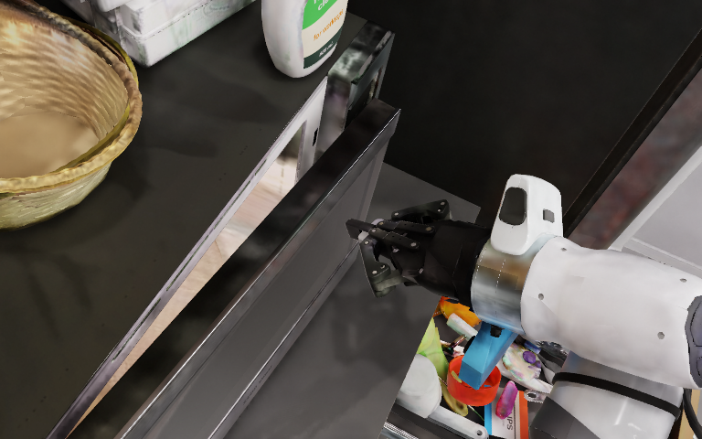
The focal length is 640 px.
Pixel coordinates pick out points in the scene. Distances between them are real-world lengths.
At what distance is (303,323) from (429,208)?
0.226 metres

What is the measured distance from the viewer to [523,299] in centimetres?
49.6

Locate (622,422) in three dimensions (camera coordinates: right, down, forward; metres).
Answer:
(0.207, 0.155, 0.489)

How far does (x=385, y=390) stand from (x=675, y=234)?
1170mm

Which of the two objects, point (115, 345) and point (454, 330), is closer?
point (115, 345)

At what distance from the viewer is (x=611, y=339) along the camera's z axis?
0.452 m

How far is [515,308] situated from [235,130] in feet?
0.942

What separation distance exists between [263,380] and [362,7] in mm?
467

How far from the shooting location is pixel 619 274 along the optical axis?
46.0 cm

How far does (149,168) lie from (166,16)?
146 mm

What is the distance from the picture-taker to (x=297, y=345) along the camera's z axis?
0.800 m

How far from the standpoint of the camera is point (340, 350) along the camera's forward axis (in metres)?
0.804

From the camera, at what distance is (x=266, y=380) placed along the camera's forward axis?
0.770m

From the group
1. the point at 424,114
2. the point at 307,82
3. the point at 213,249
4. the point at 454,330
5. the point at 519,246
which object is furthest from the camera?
the point at 454,330

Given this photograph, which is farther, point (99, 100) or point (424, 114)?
point (424, 114)

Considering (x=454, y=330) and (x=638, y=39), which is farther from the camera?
(x=454, y=330)

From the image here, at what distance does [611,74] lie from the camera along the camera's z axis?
702mm

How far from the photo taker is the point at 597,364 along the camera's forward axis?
0.517 meters

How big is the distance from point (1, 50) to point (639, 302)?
1.706 feet

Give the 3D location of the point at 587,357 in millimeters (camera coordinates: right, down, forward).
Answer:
(179, 104, 484)

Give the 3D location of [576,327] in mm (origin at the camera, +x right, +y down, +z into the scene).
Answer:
(166, 80, 470)

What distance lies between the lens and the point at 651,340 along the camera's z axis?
43.5cm

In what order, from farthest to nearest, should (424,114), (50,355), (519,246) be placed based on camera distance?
1. (424,114)
2. (519,246)
3. (50,355)
